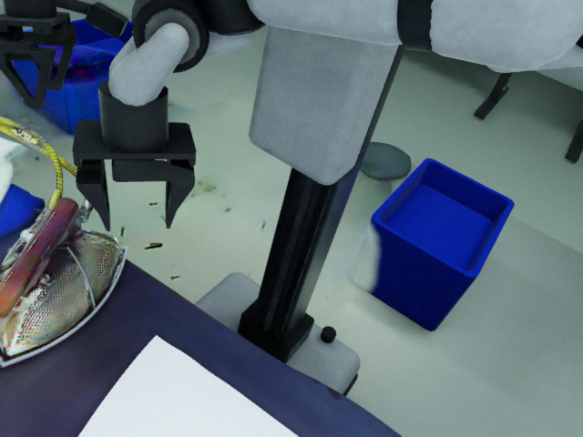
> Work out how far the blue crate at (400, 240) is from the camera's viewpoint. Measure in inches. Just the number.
61.5
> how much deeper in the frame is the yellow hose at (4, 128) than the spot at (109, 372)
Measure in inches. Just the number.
3.9
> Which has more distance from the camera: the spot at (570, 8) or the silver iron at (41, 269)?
silver iron at (41, 269)
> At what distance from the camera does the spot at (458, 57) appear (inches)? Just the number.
12.1
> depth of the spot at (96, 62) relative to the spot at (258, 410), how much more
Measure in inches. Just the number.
56.7
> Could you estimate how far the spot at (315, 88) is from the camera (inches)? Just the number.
25.5
